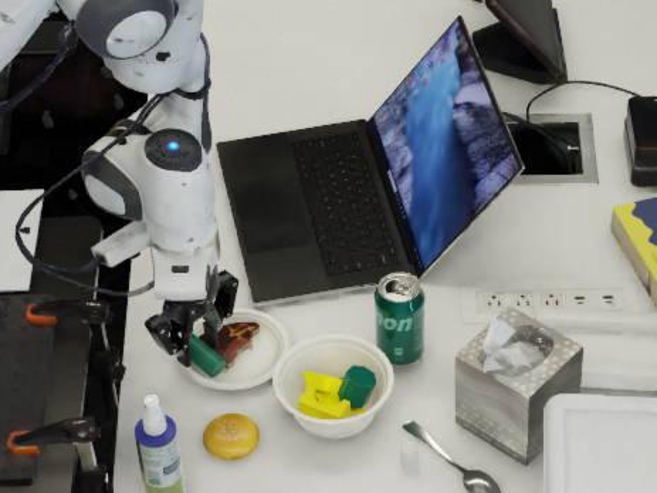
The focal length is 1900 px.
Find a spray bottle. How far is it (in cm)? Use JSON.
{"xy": [166, 453], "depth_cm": 227.1}
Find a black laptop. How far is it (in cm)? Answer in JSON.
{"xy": [293, 218], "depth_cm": 269.7}
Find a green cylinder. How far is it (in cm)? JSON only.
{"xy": [199, 347], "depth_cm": 249.8}
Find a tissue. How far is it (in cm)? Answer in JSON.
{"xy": [505, 331], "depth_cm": 231.6}
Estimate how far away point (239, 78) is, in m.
2.953
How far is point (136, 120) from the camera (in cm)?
231.0
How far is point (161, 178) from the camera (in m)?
2.239
